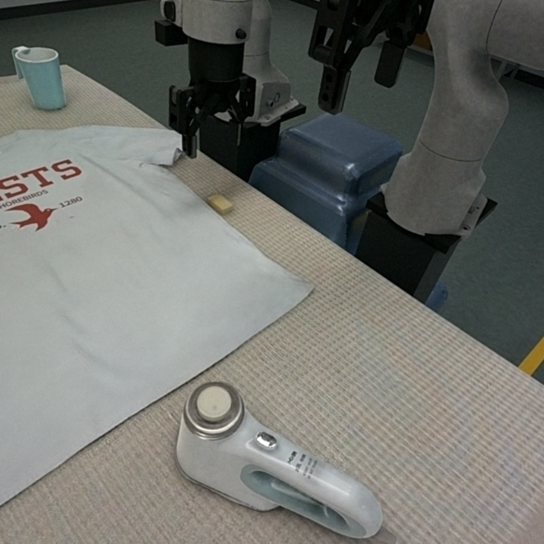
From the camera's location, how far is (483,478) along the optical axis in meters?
0.46

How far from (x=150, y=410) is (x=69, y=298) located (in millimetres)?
205

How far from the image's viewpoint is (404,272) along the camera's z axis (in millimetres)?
795

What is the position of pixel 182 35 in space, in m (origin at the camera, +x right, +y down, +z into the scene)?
(-0.123, -0.325, 0.583)

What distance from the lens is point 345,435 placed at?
481 millimetres

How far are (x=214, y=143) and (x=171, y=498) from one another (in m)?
0.81

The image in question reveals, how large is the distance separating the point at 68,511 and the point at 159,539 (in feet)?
0.30

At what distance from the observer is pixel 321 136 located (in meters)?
0.91

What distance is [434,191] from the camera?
0.69 meters

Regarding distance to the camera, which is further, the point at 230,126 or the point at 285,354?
the point at 230,126

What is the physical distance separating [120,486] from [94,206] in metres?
0.46

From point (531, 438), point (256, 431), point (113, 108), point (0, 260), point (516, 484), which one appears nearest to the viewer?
point (256, 431)

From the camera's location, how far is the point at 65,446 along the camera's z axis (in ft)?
1.44

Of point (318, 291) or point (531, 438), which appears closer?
point (531, 438)

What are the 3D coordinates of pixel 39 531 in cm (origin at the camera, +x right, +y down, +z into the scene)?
(-21.3, 23.7, 38.7)

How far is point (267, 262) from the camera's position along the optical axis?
0.66m

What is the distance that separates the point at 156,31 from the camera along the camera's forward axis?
0.58 meters

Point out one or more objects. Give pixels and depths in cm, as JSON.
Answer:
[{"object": "yellow block", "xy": [225, 208], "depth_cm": 73.2}, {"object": "white iron", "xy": [272, 461], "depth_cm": 37.2}, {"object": "light blue pitcher cup", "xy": [49, 88], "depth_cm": 89.9}]
